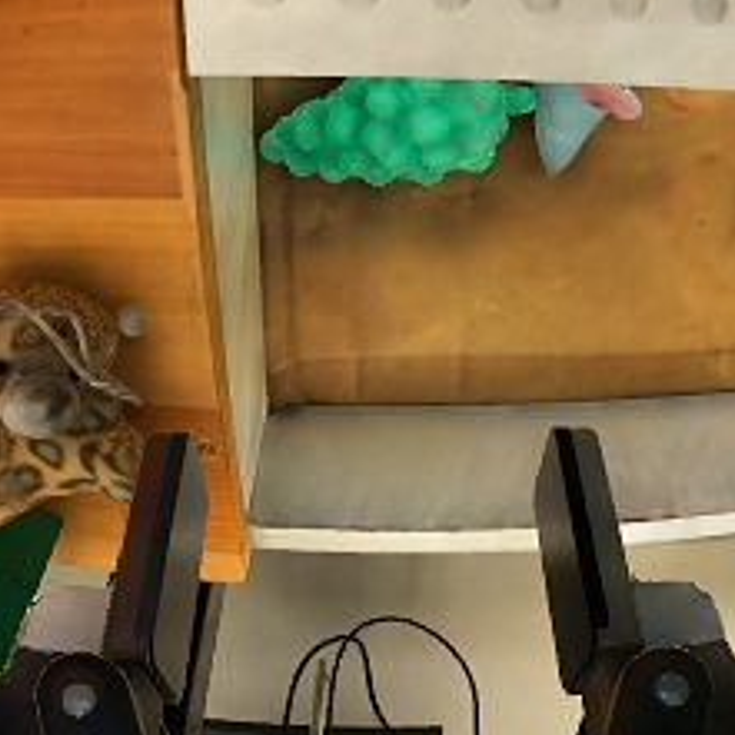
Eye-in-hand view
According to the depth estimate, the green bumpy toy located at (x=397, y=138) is 22.1 cm from the camera.
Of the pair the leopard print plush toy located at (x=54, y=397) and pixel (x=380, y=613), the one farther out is pixel (x=380, y=613).
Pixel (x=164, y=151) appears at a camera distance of 15.7 cm.
